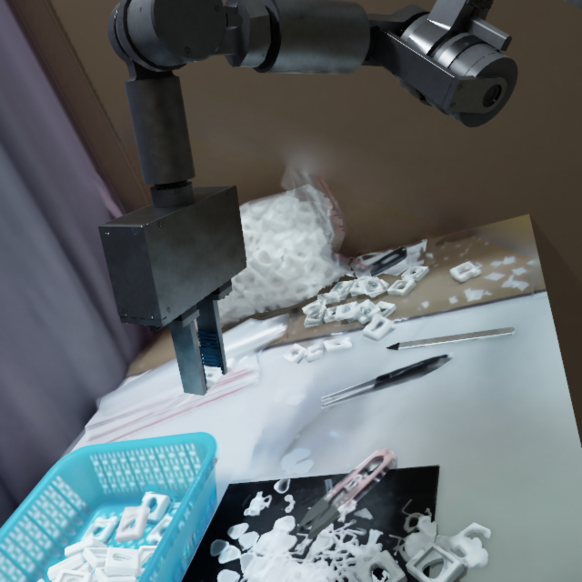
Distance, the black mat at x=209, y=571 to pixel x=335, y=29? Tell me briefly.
About 46.0 cm.
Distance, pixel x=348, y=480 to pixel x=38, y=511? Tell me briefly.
About 31.6 cm.
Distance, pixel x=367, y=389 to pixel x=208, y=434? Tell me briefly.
About 17.9 cm.
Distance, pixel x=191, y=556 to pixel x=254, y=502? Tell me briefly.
About 7.1 cm.
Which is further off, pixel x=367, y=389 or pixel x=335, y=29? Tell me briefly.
Pixel x=367, y=389 is the farther one.
